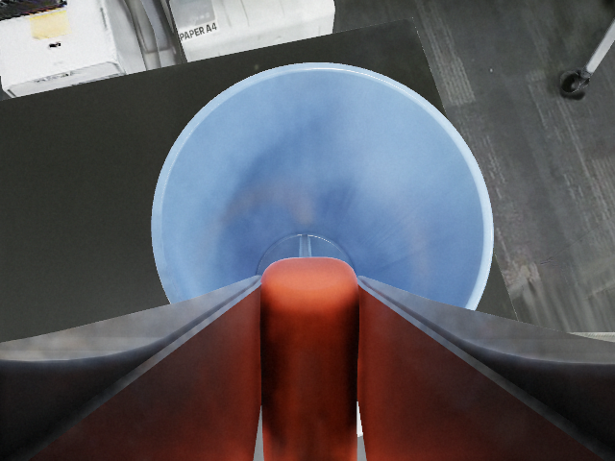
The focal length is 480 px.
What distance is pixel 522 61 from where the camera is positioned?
1.40 metres

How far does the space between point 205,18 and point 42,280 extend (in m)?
1.06

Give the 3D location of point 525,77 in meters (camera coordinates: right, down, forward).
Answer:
(0.632, -0.445, 1.392)

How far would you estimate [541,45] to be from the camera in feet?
4.65

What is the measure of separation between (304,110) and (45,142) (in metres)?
0.19

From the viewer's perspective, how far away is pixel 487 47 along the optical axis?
4.626ft

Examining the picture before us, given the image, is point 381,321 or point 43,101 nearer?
point 381,321

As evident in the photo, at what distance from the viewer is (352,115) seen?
155mm

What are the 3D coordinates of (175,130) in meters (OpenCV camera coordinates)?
(-0.076, -0.058, 0.275)

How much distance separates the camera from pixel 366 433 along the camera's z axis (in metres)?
0.08

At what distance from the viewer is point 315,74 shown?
0.455 feet

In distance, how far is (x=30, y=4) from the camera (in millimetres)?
942

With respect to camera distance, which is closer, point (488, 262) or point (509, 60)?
point (488, 262)

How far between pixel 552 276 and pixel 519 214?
0.18 meters

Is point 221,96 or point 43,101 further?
point 43,101

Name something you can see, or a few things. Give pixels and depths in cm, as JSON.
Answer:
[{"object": "chair", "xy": [577, 77], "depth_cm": 132.9}]

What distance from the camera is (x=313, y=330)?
78 millimetres

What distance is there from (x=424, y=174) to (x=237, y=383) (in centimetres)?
10.9
